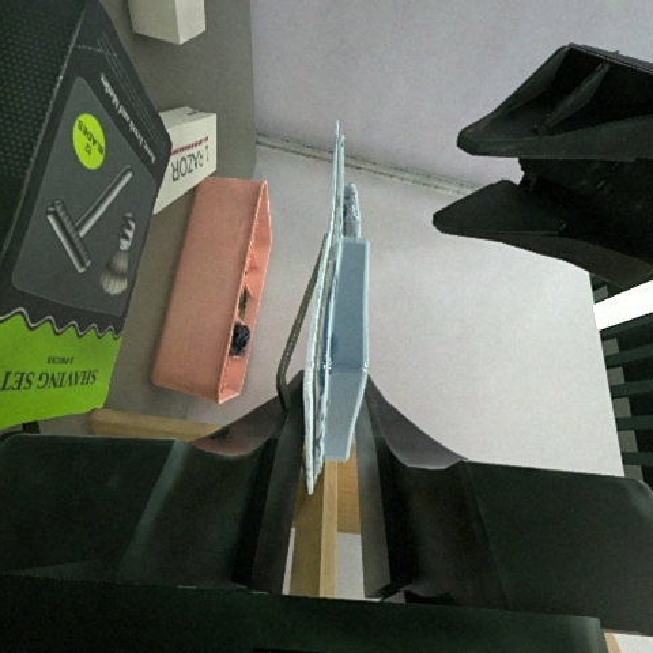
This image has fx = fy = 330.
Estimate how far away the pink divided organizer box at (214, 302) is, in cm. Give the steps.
Actual span ≈ 28.3 cm
Opposite edges: (192, 394), (245, 179)
Span in pixels = √((245 - 192)² + (394 - 179)²) = 221 px
Depth = focal length × actual span / span in pixels = 330 × 28.3 / 221 = 42.3 cm
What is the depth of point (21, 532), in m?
0.029
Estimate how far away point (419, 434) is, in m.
0.085
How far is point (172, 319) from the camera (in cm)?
40.2
